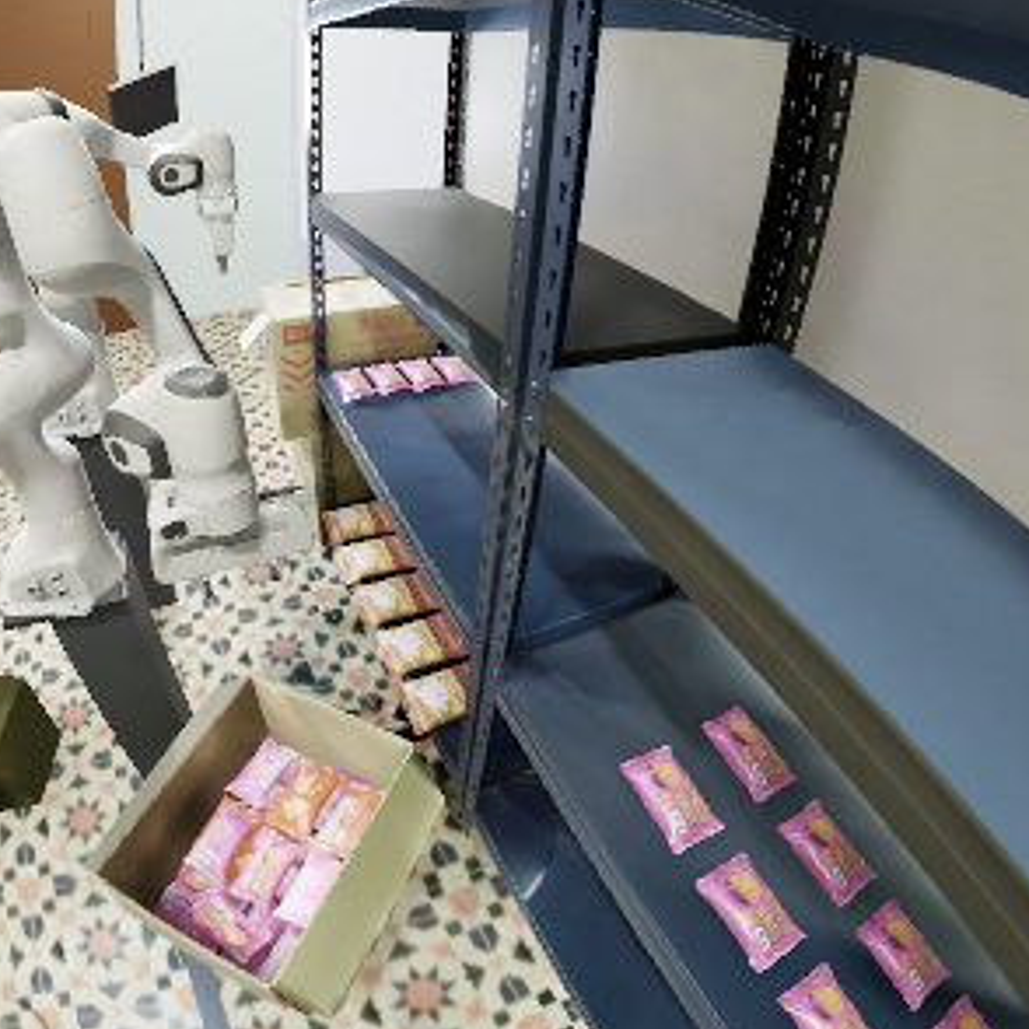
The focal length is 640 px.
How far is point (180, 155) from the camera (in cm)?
103.4
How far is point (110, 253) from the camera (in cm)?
55.6
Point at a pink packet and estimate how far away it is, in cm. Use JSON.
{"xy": [264, 859], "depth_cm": 89.2}
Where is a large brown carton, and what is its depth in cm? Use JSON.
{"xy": [292, 390], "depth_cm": 151.4}
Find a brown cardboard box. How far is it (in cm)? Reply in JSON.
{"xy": [320, 957], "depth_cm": 69.3}
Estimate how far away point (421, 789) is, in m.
0.946
